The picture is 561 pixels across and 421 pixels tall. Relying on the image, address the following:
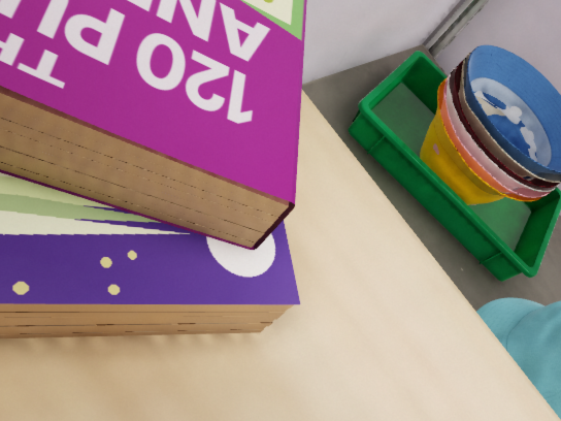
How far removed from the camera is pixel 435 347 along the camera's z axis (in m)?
0.174

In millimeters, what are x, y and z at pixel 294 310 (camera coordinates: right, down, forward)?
(4, 27, 157)

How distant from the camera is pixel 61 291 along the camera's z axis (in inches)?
4.39

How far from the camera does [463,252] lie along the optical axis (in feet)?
2.932

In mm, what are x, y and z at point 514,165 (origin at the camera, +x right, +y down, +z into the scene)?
(326, -62, 786)

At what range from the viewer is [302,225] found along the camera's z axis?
17.5 centimetres

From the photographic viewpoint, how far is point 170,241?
5.03 inches

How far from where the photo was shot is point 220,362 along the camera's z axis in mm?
140

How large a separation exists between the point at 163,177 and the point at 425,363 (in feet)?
0.326

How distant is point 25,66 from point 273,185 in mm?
49

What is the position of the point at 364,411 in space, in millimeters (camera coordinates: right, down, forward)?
(23, 54, 151)

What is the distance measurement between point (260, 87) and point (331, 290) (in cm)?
6.4

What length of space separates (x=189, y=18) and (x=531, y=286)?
0.928 m

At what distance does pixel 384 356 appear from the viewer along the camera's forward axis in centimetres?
16.3

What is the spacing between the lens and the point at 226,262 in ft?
0.431

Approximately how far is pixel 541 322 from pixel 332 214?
1.392 ft

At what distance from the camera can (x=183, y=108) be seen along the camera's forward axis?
4.66 inches

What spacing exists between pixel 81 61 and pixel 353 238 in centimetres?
9.9
